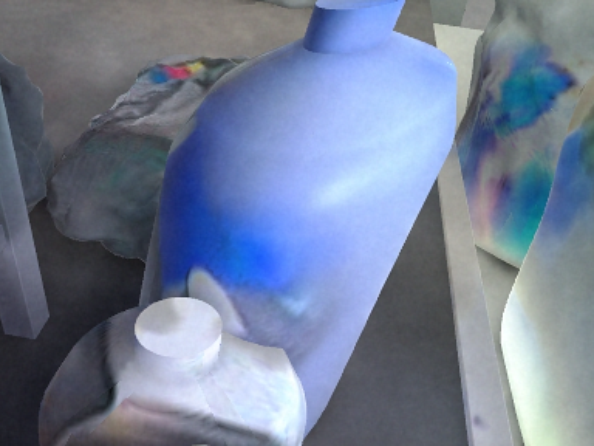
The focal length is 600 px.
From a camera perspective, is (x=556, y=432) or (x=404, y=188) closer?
(x=404, y=188)

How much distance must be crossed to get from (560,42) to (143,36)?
994 mm

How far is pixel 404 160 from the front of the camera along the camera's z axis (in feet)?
1.404

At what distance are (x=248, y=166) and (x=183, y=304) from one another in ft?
0.366

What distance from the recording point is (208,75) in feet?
3.647

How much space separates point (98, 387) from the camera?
1.383 ft

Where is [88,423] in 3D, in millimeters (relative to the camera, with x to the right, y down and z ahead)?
(-144, 139, 410)

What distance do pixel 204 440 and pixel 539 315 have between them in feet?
1.691

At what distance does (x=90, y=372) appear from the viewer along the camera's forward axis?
43.1 centimetres

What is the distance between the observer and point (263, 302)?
1.417 ft

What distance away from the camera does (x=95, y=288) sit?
0.794 meters

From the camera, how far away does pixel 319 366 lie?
1.721 feet

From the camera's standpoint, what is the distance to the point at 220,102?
50.0cm

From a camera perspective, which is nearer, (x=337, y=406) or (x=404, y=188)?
(x=404, y=188)

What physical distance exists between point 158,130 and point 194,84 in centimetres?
19.2

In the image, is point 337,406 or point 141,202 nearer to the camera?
point 337,406

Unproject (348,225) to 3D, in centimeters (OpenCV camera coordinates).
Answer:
(3.5, 0.2, 40.5)
